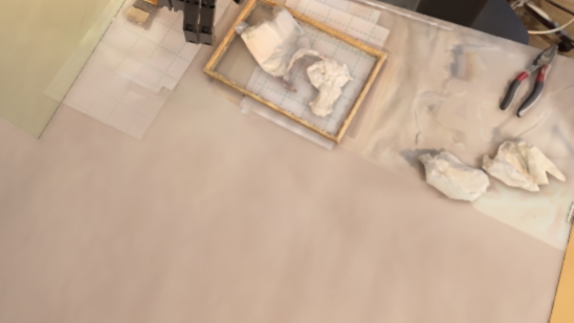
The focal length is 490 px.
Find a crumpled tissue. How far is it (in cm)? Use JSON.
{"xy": [329, 69], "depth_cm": 99.1}
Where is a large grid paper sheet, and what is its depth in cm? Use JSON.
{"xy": [145, 64], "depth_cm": 106.3}
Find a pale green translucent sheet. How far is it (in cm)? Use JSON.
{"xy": [26, 21], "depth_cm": 113.0}
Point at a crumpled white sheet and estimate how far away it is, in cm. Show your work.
Location: (273, 33)
Endpoints: (258, 63), (303, 31)
Apparent span = √((303 − 258)² + (63 − 31)²) = 55 px
True span ≈ 11.8 cm
Distance from the camera = focal length × true span / apparent span = 490 × 11.8 / 55 = 105.1 cm
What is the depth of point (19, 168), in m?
1.006
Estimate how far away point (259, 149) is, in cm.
97.0
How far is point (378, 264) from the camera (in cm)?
87.2
